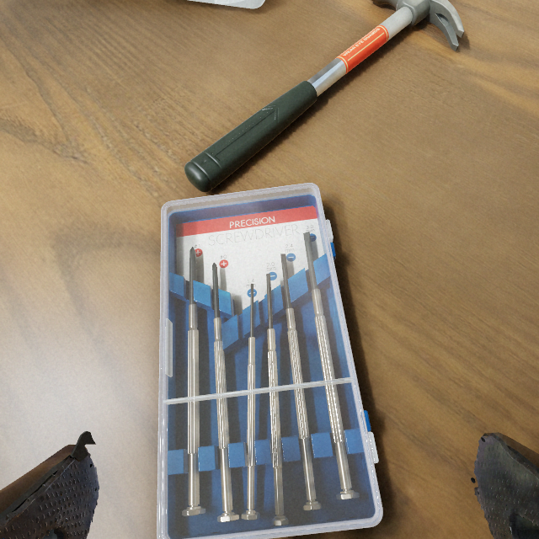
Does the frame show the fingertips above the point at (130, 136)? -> No.
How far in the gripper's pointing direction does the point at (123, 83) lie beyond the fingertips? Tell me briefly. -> Looks like 20.1 cm.
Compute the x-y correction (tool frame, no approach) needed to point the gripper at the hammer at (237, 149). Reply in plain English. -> 1.8 cm to the left and 5.3 cm up, then it's aligned.
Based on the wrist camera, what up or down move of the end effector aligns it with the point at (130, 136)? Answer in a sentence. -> Shift 5.7 cm up to line up.
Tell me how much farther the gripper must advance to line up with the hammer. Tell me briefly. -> Around 13.8 cm to go.
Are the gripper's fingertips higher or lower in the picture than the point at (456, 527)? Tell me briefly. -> The gripper's fingertips are higher in the picture.
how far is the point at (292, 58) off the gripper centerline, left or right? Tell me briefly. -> 1.2 cm to the right, roughly.
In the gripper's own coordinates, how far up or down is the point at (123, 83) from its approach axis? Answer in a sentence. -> The up/down move of the end effector in its own frame that lines it up with the point at (123, 83) is 8.5 cm up.
